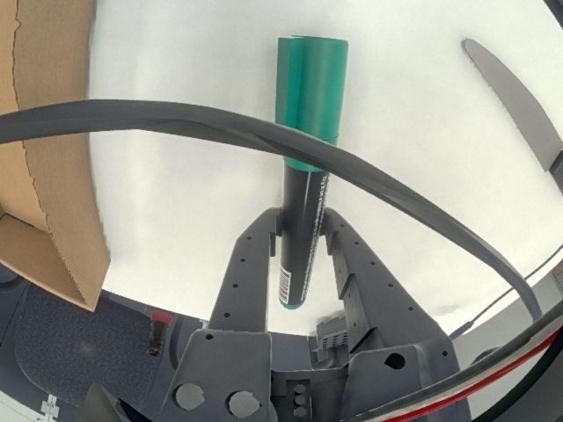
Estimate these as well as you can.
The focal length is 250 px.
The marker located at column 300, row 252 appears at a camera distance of 4.0 inches.
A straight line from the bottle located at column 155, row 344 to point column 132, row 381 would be 13.6 inches long.
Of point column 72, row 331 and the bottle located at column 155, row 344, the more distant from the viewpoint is point column 72, row 331.
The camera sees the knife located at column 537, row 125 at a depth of 3.3 inches.
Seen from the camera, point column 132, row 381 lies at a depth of 19.3 inches.
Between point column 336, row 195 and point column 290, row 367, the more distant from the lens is point column 290, row 367.
